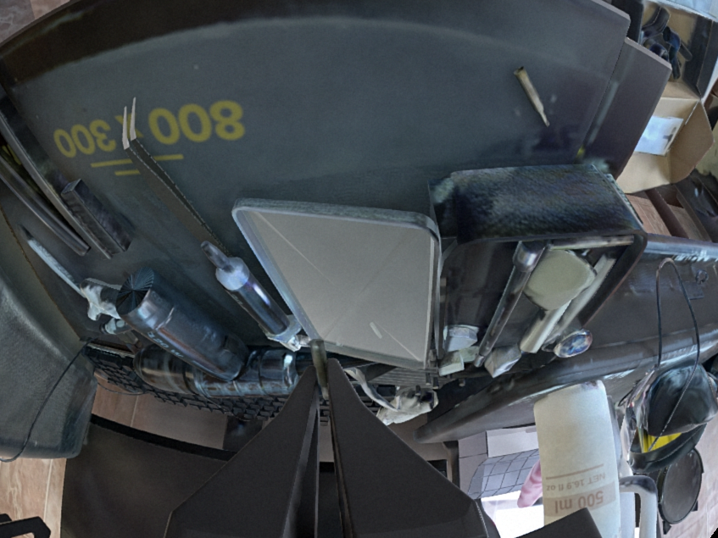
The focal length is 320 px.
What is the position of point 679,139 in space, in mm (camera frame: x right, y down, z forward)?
(595, -221, 348)

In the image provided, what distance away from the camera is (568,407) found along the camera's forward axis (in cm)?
20.4

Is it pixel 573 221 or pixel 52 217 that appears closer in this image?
pixel 573 221

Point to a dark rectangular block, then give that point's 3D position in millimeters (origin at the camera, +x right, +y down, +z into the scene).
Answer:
[77, 196], at (-145, -36, 119)

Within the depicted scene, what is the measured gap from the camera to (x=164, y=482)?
0.339 meters

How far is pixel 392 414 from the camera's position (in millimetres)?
332

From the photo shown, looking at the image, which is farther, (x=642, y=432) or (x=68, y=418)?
(x=642, y=432)

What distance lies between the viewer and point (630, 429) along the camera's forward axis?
0.942 ft

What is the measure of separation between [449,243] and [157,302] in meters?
0.169

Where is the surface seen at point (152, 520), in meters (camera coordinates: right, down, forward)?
(-0.291, 0.376, 0.301)

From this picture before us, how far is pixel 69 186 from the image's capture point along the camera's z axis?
0.118m

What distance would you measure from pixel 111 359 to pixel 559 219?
475mm

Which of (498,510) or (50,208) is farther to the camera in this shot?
(498,510)

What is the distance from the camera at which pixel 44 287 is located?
0.223 m

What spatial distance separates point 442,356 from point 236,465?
0.162 meters

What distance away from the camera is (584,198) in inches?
4.14

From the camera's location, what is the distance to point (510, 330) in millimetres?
179

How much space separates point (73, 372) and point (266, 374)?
286mm
